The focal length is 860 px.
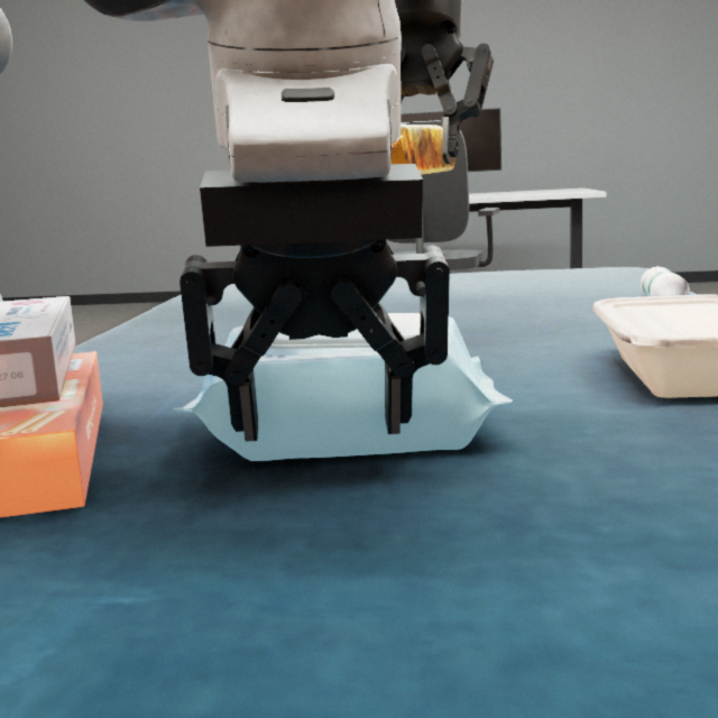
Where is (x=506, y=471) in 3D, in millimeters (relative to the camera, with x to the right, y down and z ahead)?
(83, 63, 482)

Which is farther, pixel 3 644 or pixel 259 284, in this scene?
pixel 259 284

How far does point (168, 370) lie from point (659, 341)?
1.403 feet

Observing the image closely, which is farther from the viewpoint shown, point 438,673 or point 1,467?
point 1,467

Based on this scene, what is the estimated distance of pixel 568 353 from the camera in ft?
2.518

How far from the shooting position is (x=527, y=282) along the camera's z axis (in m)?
1.240

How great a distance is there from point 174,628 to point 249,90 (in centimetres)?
21.7

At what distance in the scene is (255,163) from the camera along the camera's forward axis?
33.3cm

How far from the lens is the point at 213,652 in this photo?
0.314 m

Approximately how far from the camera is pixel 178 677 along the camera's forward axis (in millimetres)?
300

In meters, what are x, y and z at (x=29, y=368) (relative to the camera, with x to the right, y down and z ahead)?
(-0.195, 0.006, 0.509)

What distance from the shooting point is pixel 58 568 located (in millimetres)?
390

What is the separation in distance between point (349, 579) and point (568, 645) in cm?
9.8

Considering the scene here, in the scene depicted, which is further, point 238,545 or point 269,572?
point 238,545

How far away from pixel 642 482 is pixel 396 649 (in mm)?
203

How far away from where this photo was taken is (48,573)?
38.5 centimetres

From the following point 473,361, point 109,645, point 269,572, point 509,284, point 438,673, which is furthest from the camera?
point 509,284

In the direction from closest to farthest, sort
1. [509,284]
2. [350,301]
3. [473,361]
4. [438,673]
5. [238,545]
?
[438,673], [238,545], [350,301], [473,361], [509,284]

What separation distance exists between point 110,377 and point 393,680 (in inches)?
21.29

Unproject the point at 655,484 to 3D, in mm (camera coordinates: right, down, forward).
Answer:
(156, 66, 453)

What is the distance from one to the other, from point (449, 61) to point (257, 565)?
55.1 cm

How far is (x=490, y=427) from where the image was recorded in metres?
0.564

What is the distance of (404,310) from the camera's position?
1052 mm
